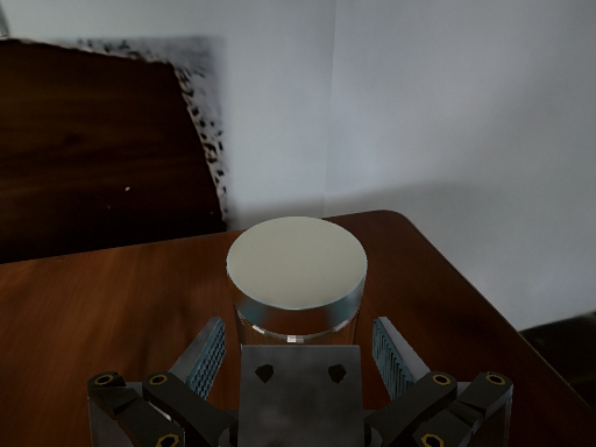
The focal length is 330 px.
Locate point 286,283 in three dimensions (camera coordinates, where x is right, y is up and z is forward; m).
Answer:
(-0.005, -0.029, 0.159)

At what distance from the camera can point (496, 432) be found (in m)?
0.118

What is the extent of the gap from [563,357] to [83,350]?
4.190 feet

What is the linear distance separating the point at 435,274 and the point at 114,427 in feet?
0.973

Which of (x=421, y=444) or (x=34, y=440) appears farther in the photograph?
(x=34, y=440)

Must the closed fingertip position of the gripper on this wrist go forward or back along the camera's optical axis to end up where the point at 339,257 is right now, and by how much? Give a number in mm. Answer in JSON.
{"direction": "back", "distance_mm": 31}

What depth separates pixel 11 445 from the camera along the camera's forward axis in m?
0.204

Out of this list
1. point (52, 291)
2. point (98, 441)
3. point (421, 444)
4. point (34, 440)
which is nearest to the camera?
point (421, 444)

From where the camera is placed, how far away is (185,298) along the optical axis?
30.3 centimetres

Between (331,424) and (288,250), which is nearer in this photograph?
(331,424)

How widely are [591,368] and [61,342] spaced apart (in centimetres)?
132.9

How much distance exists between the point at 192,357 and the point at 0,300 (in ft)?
0.893

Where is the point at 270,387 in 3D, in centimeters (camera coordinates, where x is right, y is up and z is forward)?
(-0.6, -3.6, 7.2)

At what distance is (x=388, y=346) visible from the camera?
0.520ft

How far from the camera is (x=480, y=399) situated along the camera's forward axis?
0.110m

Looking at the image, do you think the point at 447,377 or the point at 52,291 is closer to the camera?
the point at 447,377

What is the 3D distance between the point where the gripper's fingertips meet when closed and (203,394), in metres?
0.072

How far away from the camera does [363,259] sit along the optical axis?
174 mm

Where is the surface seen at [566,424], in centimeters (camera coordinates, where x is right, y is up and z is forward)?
(17.6, -13.2, 21.5)

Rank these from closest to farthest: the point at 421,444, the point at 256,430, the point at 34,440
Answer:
the point at 256,430
the point at 421,444
the point at 34,440

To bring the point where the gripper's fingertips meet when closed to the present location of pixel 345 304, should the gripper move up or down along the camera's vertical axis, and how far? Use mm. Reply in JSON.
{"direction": "up", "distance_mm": 26}

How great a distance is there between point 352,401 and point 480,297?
11.17 inches

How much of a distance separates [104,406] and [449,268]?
1.045 ft

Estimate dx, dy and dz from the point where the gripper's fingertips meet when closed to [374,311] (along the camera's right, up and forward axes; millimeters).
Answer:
(67, -14, 86)

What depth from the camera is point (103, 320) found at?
0.924 ft

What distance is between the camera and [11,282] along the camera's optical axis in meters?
0.319

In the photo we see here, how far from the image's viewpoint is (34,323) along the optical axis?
0.916 ft
